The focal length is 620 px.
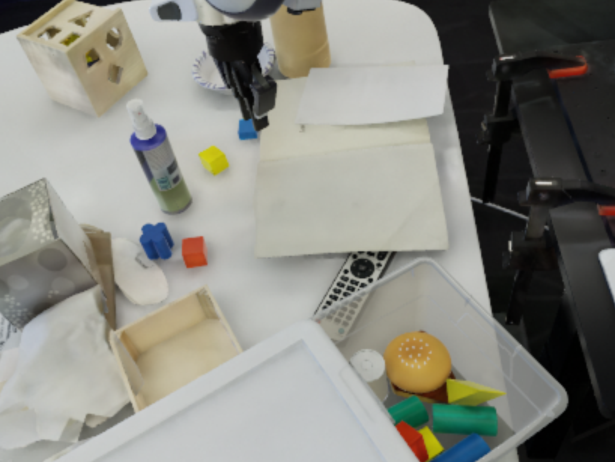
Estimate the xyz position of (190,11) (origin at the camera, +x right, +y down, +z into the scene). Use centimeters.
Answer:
(-13.5, -25.3, 69.9)

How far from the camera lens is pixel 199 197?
923 millimetres

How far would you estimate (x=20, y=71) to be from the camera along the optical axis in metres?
1.225

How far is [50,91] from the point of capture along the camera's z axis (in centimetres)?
111.9

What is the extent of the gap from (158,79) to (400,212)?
581 millimetres

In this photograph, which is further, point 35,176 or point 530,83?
point 35,176

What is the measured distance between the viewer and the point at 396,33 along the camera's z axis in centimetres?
111.8

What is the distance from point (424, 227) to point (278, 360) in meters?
0.284

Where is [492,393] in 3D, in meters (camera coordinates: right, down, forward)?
(0.178, 0.157, 0.617)

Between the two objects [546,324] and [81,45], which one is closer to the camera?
[81,45]

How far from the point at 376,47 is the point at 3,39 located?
2.726 ft

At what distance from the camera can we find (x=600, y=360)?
53.4 centimetres

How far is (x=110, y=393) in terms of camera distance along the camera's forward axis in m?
0.675

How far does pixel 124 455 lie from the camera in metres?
0.563

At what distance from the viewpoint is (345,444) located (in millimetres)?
542

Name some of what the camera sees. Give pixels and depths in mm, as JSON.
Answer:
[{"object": "spray bottle", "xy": [152, 161], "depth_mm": 820}, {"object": "crumpled paper", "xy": [90, 376], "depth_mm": 686}, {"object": "wooden shape sorter cube", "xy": [90, 95], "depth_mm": 1052}, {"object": "cream open book", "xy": [390, 166], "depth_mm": 852}, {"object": "grey box", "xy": [9, 241], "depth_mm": 666}, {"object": "white paper", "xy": [387, 104], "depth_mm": 925}]

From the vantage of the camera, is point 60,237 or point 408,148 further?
point 408,148

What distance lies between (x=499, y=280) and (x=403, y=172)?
0.907 meters
